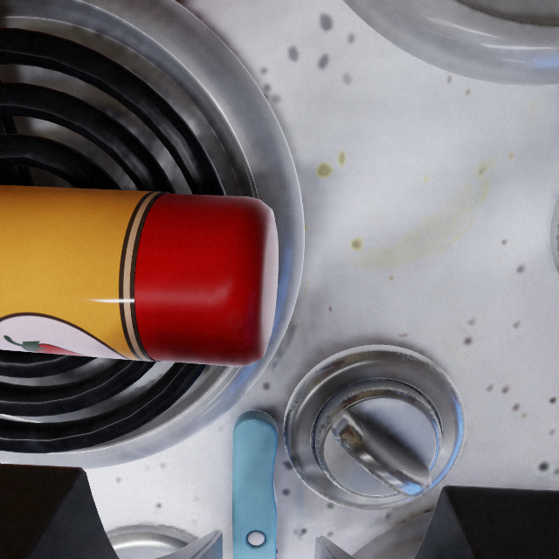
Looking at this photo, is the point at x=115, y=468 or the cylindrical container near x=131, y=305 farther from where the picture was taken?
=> the point at x=115, y=468
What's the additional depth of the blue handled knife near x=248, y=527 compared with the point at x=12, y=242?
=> 6.9 centimetres
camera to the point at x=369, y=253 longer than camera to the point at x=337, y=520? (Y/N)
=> N
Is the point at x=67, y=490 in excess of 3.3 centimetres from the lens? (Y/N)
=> Y
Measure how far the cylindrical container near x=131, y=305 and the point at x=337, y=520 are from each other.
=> 11.6 centimetres
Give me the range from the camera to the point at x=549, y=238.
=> 13.7 centimetres
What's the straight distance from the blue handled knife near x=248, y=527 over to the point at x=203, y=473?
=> 2.2 centimetres
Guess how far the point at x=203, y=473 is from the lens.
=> 15.6 centimetres
